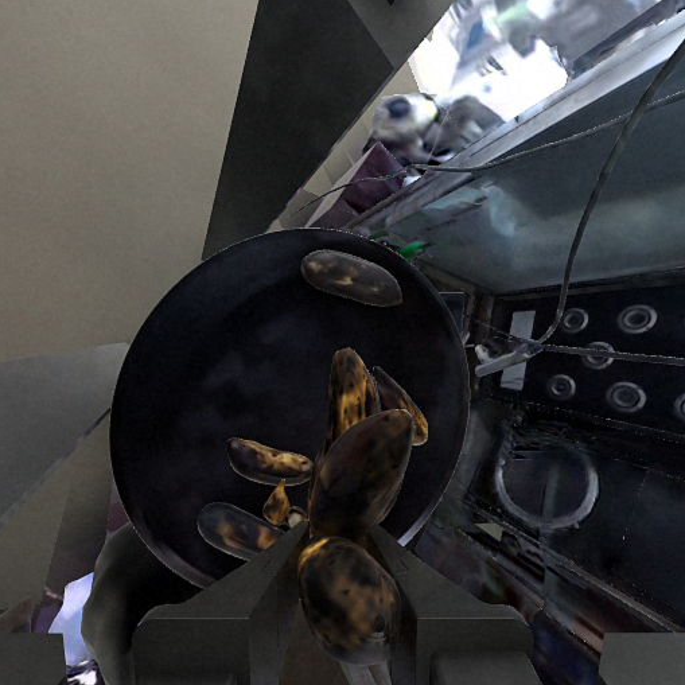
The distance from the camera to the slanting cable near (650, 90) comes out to 187 mm.
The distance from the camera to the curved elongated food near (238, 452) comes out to 223 mm.
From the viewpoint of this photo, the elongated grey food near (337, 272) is 235 mm away.
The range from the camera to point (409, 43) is 303 mm.
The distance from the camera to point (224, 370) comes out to 233 mm.
